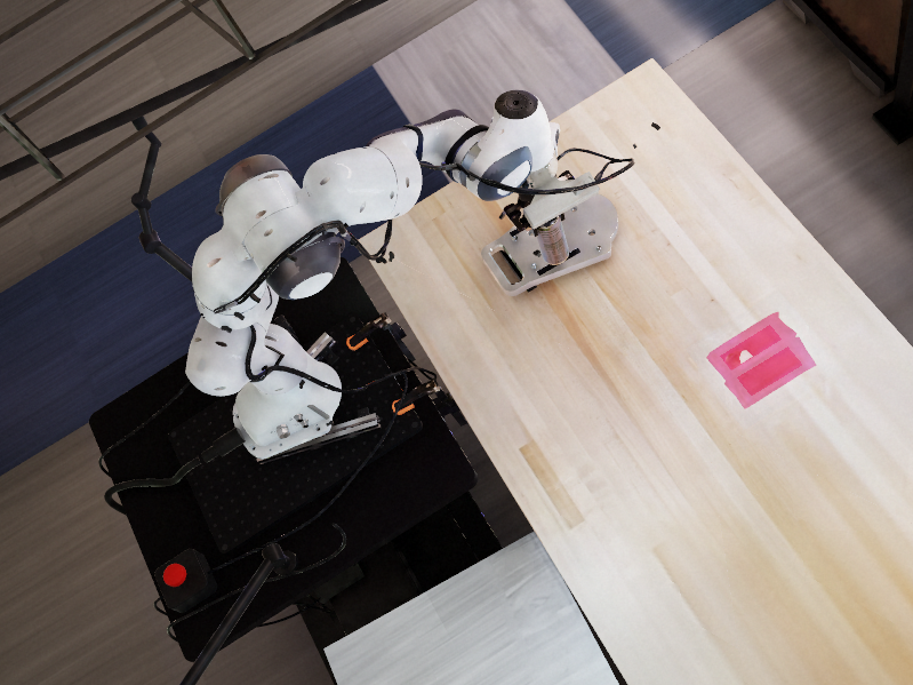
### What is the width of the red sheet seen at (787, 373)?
0.22 metres.

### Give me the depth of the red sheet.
2.04 metres.

